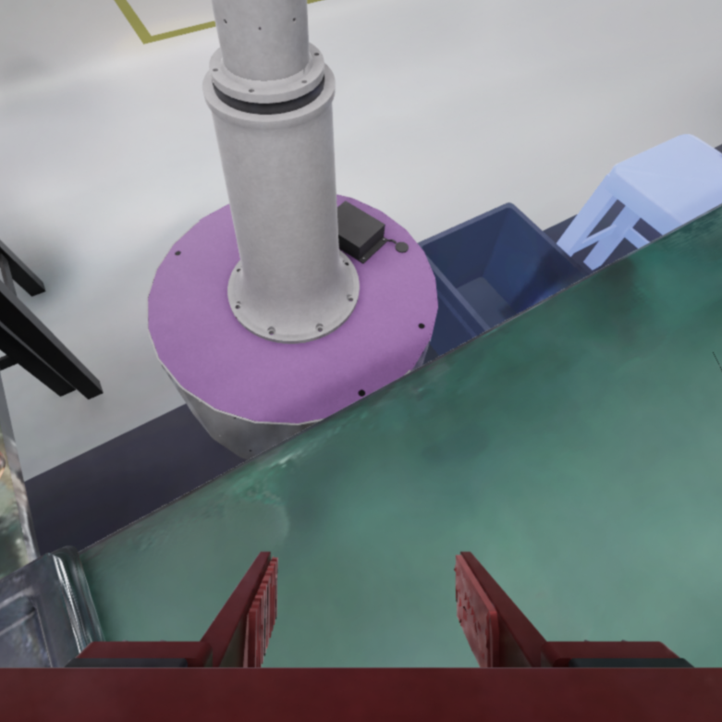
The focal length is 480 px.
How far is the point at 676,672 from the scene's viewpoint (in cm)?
9.1

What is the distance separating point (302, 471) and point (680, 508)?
0.799 feet

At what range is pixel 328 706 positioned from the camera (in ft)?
0.266

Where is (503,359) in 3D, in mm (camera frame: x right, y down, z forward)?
(107, -3, 365)

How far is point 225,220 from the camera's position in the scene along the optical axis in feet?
3.265

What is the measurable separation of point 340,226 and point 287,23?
493 mm

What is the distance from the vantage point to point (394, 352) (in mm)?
859

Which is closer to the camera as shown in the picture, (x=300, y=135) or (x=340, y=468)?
(x=340, y=468)

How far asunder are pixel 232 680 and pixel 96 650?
3.5cm

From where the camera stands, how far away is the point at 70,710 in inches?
3.12

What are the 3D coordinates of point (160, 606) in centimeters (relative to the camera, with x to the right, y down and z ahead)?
(-11.4, 13.8, 27.9)

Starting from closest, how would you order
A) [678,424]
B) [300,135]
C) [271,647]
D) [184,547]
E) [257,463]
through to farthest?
[271,647], [184,547], [257,463], [678,424], [300,135]

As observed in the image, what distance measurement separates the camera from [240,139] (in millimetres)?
545

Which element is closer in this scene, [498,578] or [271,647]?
[271,647]

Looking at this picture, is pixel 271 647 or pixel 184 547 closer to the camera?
pixel 271 647

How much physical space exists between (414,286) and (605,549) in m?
0.682

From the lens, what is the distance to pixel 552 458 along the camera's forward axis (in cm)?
33.1

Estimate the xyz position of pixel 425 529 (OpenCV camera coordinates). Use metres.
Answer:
(0.039, 0.103, 0.306)

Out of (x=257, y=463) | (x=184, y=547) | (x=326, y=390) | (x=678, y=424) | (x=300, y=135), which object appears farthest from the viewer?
(x=326, y=390)

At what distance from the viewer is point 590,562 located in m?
0.302

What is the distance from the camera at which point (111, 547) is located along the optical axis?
11.49 inches

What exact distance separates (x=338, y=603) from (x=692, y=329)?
1.108 feet

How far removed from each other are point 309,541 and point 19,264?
124.2 cm
